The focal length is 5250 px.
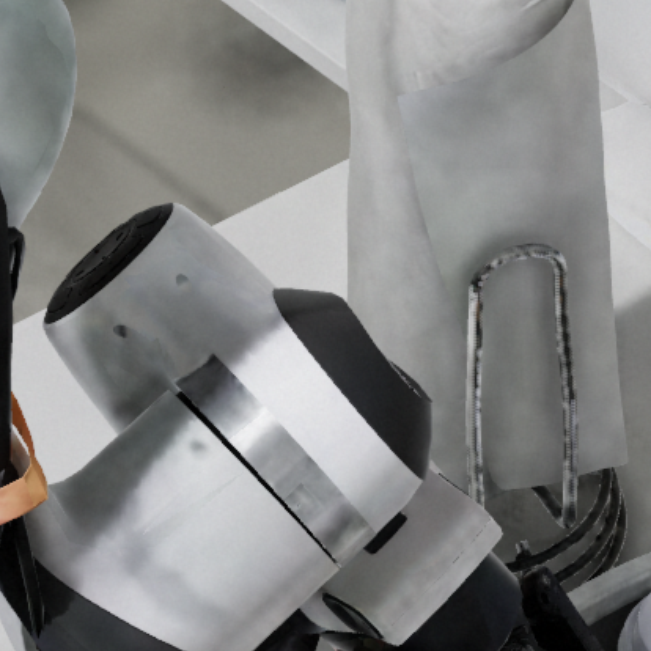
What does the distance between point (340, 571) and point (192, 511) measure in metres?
0.120

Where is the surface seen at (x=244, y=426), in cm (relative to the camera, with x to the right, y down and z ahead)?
(-3.0, 3.8, 197.0)

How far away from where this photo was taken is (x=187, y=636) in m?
1.972

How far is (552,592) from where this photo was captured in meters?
2.205

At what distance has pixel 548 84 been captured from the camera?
224.6cm

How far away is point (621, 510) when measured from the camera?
2.456 metres

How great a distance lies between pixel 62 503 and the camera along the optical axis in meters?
1.976

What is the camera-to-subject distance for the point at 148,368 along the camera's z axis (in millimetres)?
2036

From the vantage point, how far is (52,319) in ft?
6.741

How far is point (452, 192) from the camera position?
226.3cm

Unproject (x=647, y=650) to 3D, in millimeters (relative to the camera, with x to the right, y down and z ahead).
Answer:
(143, 145, 2335)

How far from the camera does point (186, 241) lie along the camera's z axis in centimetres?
204.2

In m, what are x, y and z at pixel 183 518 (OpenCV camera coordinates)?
(-0.053, 0.072, 1.966)
